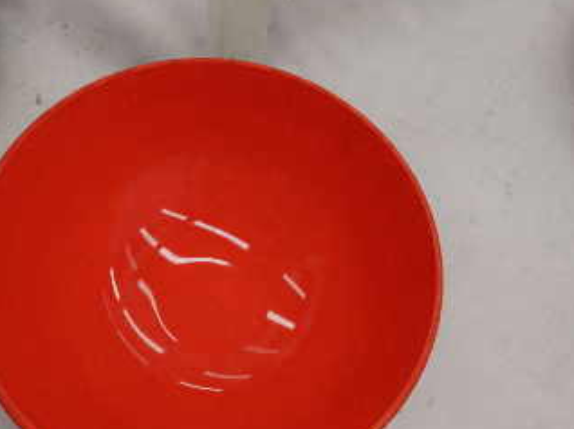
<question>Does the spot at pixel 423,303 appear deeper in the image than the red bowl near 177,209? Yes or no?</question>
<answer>no</answer>
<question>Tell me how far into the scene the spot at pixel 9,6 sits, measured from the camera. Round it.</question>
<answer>approx. 25 cm</answer>
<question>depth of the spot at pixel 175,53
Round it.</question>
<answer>approx. 25 cm</answer>
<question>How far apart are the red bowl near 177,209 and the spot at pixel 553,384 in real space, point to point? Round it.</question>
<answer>approx. 14 cm</answer>
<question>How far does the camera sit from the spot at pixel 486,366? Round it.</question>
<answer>approx. 22 cm</answer>
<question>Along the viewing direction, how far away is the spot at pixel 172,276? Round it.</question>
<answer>approx. 20 cm</answer>
